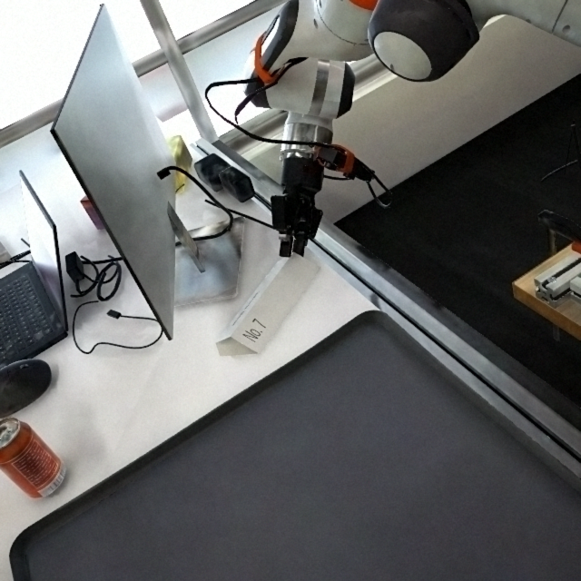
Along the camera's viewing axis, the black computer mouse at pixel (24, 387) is 43.2 inches out.
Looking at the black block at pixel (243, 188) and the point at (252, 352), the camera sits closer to the point at (252, 352).
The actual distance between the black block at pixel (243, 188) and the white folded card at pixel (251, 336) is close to 17.6 inches.
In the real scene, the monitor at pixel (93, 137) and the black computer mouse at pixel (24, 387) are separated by 18.7 inches, point to point.
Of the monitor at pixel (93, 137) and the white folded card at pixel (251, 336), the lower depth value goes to the monitor.
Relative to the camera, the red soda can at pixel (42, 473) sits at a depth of 35.9 inches.
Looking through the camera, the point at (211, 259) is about 49.6 inches away.
